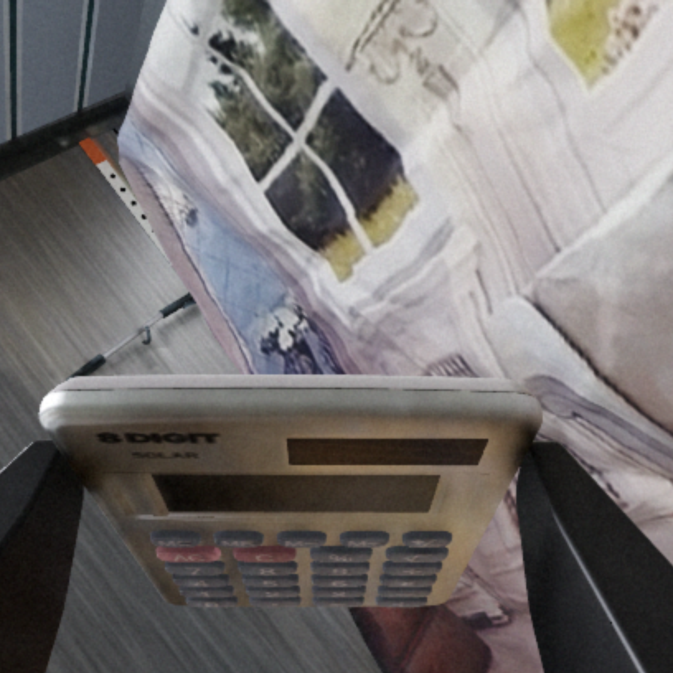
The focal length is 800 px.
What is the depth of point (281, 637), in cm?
195.4
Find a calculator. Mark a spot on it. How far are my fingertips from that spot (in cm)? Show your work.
Where the fingertips would meet: at (284, 468), depth ≈ 10.4 cm
Calculator: at (225, 489), depth ≈ 10.7 cm
Forward = object depth - fingertip depth = 10.7 - 10.4 = 0.3 cm
Right of the fingertips ≈ -0.8 cm
Down from the fingertips ≈ 0.3 cm
Straight-line distance = √(forward² + right² + down²) = √(0.3² + (-0.8)² + 0.3²) = 0.9 cm
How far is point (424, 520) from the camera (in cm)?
11.6
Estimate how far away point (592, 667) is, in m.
0.079
